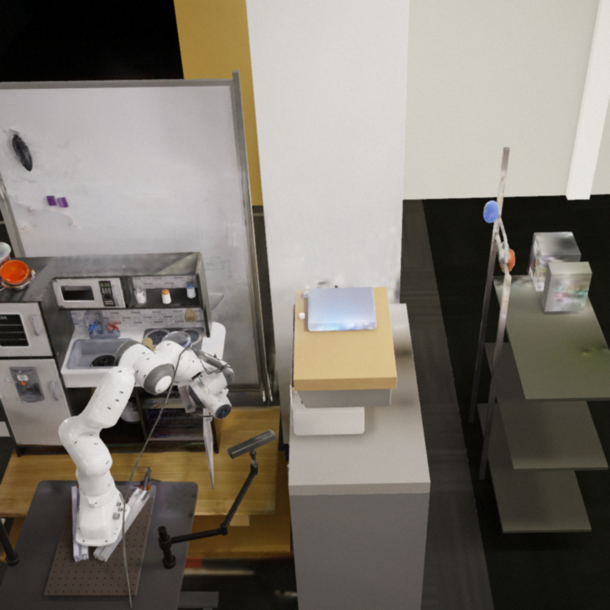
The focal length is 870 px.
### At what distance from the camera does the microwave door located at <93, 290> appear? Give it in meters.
3.49 m

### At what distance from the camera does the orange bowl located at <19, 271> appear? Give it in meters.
3.45 m

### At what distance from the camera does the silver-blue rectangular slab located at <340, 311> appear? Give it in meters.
2.96 m

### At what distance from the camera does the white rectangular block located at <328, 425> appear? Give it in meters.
2.92 m

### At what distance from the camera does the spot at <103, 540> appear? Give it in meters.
2.97 m

